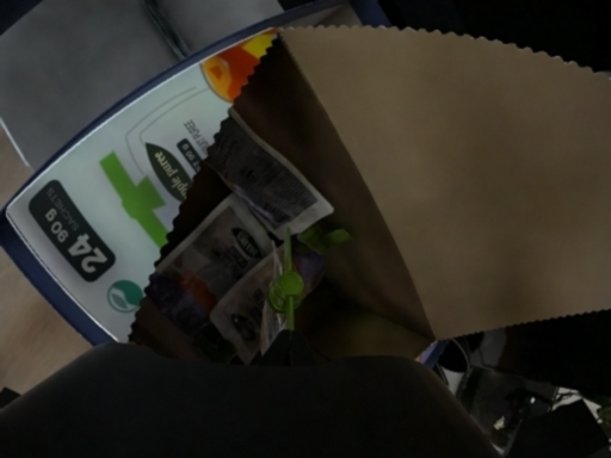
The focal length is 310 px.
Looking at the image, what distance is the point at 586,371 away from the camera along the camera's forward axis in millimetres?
287

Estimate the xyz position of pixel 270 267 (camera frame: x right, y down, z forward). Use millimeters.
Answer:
(-28, 31, 246)

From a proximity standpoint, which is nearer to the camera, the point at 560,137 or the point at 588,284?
the point at 560,137

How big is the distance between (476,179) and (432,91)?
0.043m

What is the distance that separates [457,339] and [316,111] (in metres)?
0.412

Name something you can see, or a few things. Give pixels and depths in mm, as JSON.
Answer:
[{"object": "food pouch", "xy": [291, 282], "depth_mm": 145}, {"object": "sachet", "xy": [273, 203], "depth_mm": 215}]

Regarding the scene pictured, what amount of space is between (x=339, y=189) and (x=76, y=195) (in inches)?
5.48

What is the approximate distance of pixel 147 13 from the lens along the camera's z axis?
20.8 cm

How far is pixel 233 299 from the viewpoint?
0.227m

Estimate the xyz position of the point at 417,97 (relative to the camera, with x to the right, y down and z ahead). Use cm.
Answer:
(4.5, -5.3, 11.3)

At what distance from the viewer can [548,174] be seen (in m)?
0.098

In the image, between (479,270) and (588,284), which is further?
(479,270)

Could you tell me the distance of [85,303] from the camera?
3.66 inches

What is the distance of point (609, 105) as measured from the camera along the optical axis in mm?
64

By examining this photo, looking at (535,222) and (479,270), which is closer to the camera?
(535,222)

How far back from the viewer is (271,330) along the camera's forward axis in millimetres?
179

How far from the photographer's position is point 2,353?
1.625 ft

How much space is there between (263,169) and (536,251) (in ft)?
0.551
